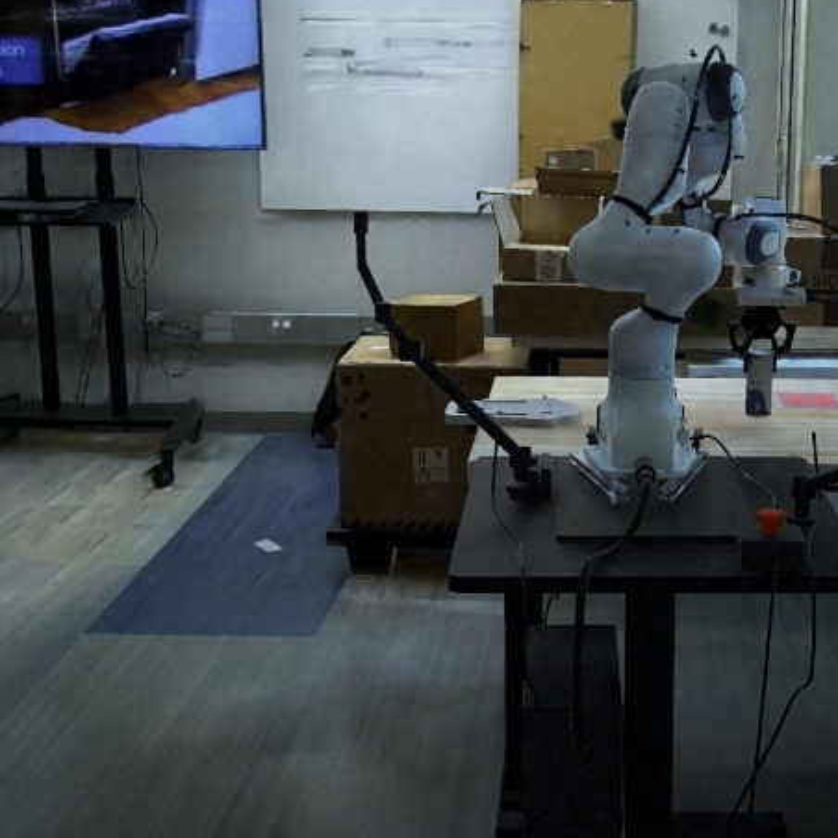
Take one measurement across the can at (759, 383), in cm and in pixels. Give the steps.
Real size ≈ 14.1 cm
Edges: (759, 348), (759, 418)
Size in the image = 418 − 348 = 70 px
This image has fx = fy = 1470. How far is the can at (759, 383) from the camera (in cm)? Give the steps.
Distance = focal length × real size ÷ size in the image = 1470 × 14.1 ÷ 70 = 296.1 cm
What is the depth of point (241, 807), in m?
2.949
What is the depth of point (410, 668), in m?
3.625
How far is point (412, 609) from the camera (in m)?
4.014
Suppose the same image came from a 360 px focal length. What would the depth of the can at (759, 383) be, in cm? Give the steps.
Distance = focal length × real size ÷ size in the image = 360 × 14.1 ÷ 70 = 72.5 cm
